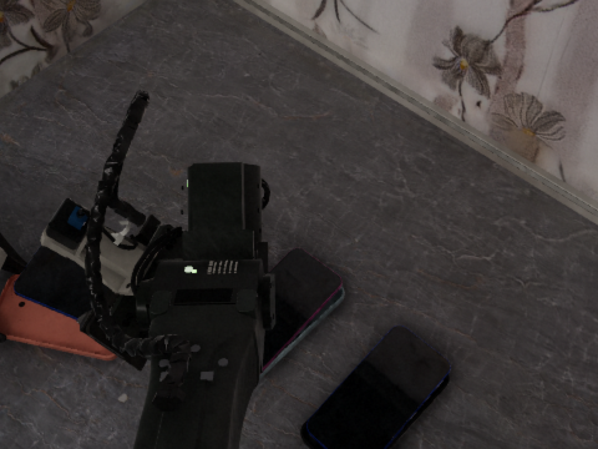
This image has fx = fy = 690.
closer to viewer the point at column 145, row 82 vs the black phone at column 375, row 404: black phone at column 375, row 404
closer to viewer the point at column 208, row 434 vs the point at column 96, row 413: point at column 208, row 434
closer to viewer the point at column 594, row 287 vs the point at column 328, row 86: point at column 594, row 287
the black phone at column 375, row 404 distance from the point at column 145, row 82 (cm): 54.4
